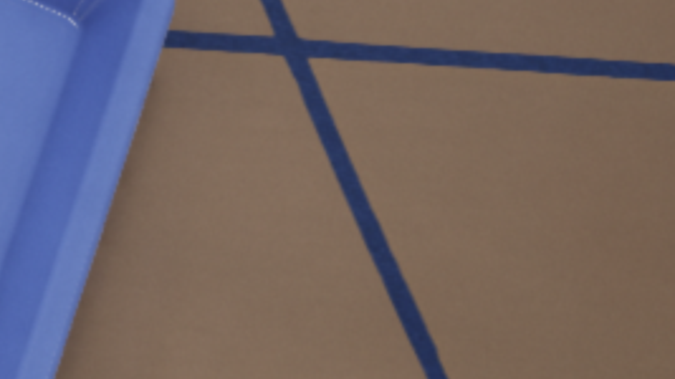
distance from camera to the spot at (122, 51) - 2.43 meters
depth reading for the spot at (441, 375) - 2.41 meters
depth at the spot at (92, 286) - 2.37 meters
